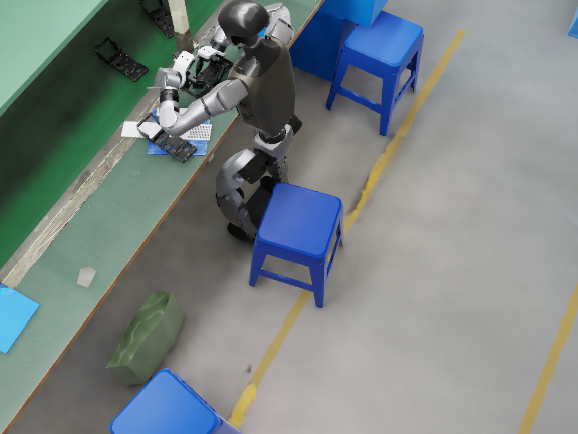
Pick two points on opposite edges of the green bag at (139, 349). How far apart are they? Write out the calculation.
True size ≈ 36.7 cm
Edge pixels: (119, 378), (175, 300)
Apparent size = √((175 - 119)² + (378 - 300)²) = 96 px
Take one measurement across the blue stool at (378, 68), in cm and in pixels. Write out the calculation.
True size ≈ 41.8 cm
Edge pixels: (364, 105), (400, 17)
Apparent size = √((400 - 364)² + (105 - 17)²) = 95 px
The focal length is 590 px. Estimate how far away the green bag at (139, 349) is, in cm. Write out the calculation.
Depth = focal length · true size / apparent size = 590 · 36.7 / 96 = 225.6 cm
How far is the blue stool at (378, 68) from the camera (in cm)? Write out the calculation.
Depth = focal length · true size / apparent size = 590 · 41.8 / 95 = 259.6 cm
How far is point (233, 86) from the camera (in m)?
1.74
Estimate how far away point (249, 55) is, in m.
1.73
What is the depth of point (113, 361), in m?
2.15
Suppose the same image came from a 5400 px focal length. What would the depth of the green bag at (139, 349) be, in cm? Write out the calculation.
Depth = focal length · true size / apparent size = 5400 · 36.7 / 96 = 2064.4 cm
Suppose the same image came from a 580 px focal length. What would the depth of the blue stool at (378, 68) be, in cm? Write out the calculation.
Depth = focal length · true size / apparent size = 580 · 41.8 / 95 = 255.2 cm
